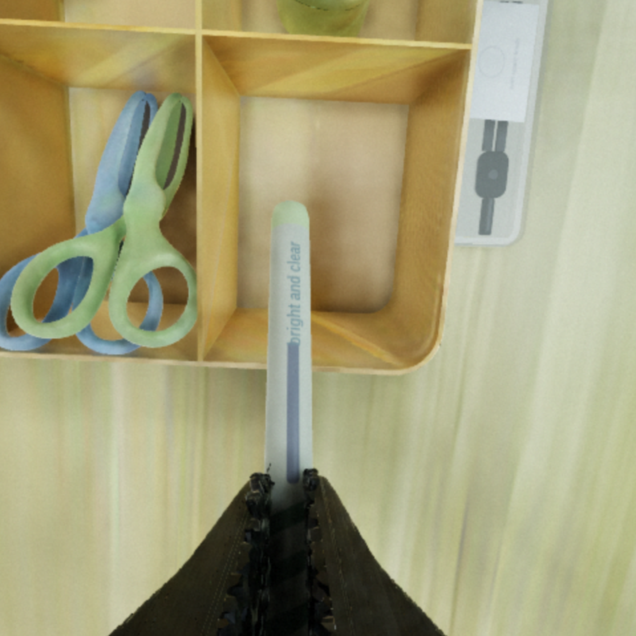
| est. distance the light green container at [298, 13] to the green scissors at [152, 161] | 8.3 cm |
| distance from camera to the light green container at [298, 13] | 17.7 cm |
| the green scissors at [152, 161]-the spot at [527, 263] closer to camera | the green scissors at [152, 161] |
| straight-line distance the spot at [116, 396] to the spot at [527, 263] | 23.1 cm |
| the spot at [237, 153] depth value | 20.9 cm |
